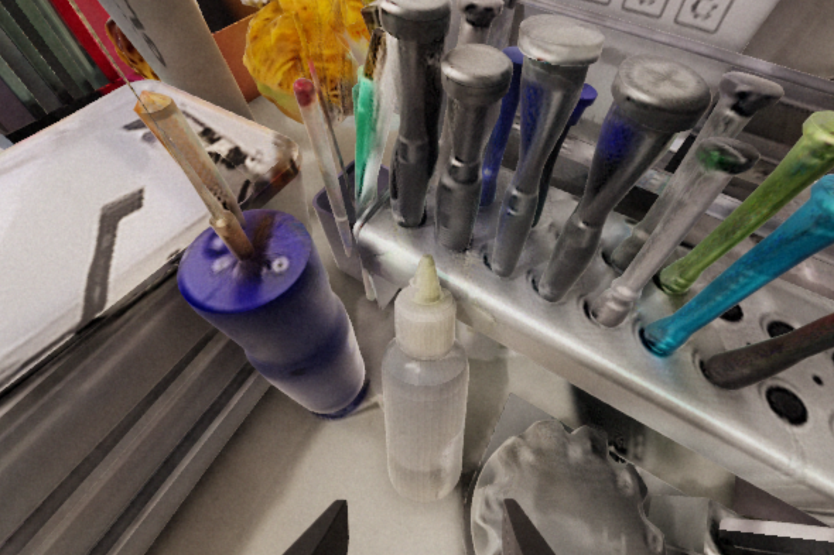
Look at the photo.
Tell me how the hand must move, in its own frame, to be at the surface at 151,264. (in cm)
left 8.2, up 6.4, forward 2.1

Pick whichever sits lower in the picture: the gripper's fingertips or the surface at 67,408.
The gripper's fingertips.

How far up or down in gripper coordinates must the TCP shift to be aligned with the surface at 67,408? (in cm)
up 2.7

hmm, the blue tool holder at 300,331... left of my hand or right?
left

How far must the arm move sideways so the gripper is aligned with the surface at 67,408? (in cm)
left 9.9

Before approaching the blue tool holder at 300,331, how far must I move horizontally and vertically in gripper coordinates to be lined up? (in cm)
left 4.1, up 4.1

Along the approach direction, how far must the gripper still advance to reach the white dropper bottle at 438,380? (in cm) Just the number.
4.0

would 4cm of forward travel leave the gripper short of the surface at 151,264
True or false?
False.

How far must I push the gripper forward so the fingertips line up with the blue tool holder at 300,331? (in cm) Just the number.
2.6

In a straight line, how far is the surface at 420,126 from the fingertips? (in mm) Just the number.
111

